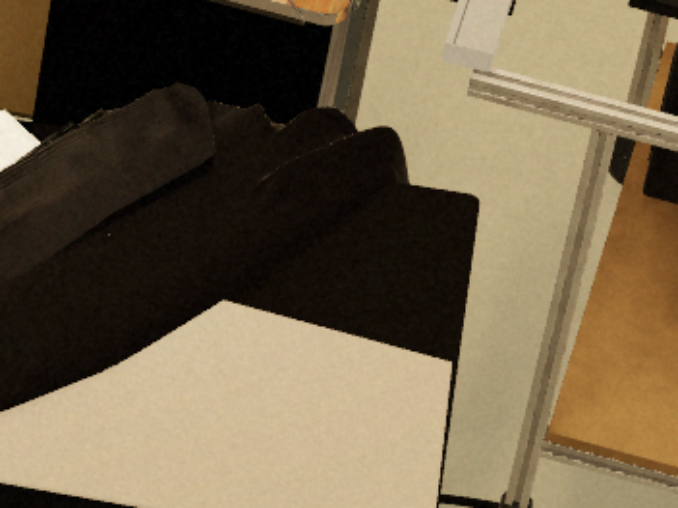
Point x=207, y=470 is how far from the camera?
approximately 4.34 m

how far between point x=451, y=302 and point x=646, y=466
approximately 0.43 m

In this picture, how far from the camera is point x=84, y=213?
approximately 4.47 m

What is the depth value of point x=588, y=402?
approximately 4.92 m

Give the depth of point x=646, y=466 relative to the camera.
approximately 4.89 m

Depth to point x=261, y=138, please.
approximately 4.59 m

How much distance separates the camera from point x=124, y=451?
approximately 4.34 m

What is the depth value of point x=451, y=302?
approximately 4.52 m

